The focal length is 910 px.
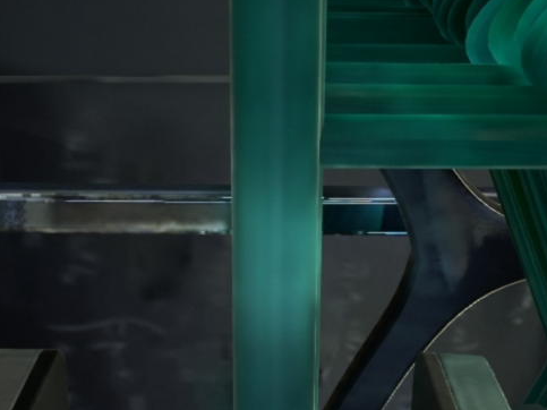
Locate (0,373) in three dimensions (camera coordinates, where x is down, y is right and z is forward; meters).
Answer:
(0.015, -0.025, 0.083)

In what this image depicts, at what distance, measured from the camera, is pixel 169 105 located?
1481 millimetres

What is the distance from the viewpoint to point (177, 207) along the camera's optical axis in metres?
0.537

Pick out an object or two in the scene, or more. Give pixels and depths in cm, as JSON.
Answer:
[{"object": "green hanger", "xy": [295, 50], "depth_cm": 8.6}]

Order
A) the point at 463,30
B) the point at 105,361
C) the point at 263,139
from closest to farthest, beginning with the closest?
1. the point at 263,139
2. the point at 463,30
3. the point at 105,361

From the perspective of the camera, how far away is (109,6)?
1379 mm

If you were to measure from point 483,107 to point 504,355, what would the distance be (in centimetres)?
178.3

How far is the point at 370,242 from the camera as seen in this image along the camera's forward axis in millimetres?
1649

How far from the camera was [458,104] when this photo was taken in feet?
0.372

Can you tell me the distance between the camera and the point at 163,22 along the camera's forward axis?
1.394 meters

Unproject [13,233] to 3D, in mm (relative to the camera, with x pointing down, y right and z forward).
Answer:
(52, -468, 1635)

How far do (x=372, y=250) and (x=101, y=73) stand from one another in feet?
1.906

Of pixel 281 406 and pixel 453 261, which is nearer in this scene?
pixel 281 406

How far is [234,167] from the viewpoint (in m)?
0.093

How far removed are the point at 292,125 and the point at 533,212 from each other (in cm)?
19.5

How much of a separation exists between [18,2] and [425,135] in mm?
1378

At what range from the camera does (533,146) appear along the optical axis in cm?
9.2

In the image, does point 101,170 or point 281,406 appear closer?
point 281,406
